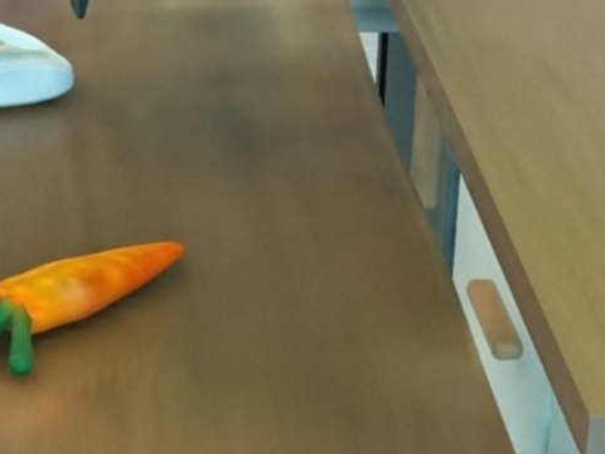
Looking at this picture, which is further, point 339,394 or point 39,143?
point 39,143

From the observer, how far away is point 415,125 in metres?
1.688

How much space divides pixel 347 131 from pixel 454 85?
28.3 centimetres

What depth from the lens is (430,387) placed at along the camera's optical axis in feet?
2.934

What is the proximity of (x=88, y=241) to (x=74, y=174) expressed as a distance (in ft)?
0.246

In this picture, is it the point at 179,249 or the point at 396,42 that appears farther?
the point at 396,42

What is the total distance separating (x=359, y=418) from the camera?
2.854 feet

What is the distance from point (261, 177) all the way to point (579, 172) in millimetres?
318

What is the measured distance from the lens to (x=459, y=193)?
5.477 ft

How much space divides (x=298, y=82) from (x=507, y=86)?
350mm

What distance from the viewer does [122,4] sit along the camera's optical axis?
129.8cm

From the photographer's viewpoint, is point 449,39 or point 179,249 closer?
point 449,39

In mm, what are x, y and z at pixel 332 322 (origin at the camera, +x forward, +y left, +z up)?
(943, -12, -39)

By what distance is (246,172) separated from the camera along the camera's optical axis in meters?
1.083

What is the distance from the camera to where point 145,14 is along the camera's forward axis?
50.54 inches

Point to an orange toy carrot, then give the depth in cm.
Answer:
(86, 295), 92.0 cm

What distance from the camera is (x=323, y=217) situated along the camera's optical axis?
103.9 cm

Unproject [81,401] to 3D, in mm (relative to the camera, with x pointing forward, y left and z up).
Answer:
(873, 84, -66)
